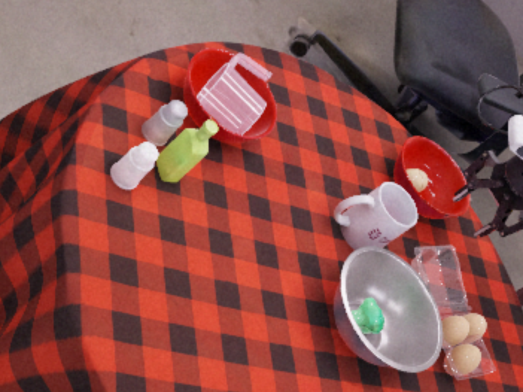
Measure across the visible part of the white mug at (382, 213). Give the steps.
Actual span ≈ 12.3 cm
Endpoints: (342, 233), (412, 200)
Span in pixels = √((412 − 342)² + (233 − 200)²) = 77 px
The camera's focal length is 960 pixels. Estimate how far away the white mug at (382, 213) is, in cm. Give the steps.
Distance from the camera = focal length × actual span ÷ span in pixels = 960 × 12.3 ÷ 77 = 153.4 cm
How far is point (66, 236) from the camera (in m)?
1.21
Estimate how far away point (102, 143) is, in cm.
132.7
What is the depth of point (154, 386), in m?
1.18
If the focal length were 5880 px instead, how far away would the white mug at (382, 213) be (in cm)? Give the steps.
Distance from the camera = focal length × actual span ÷ span in pixels = 5880 × 12.3 ÷ 77 = 939.3 cm
